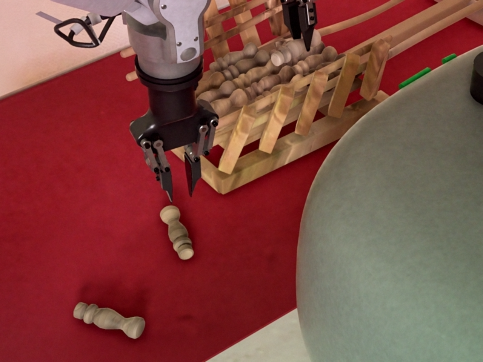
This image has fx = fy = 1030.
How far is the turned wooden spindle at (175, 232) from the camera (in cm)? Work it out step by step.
Physical size ≈ 2.2 cm
Edges: (169, 236), (186, 228)
Size in the image = sqrt((186 - 169)^2 + (236 - 228)^2) = 19 px
Depth = focal length * physical size / size in the image = 1030 * 2.2 / 19 = 119.3 cm
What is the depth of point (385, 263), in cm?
82.6
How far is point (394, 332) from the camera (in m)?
0.805
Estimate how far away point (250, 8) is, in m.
1.390
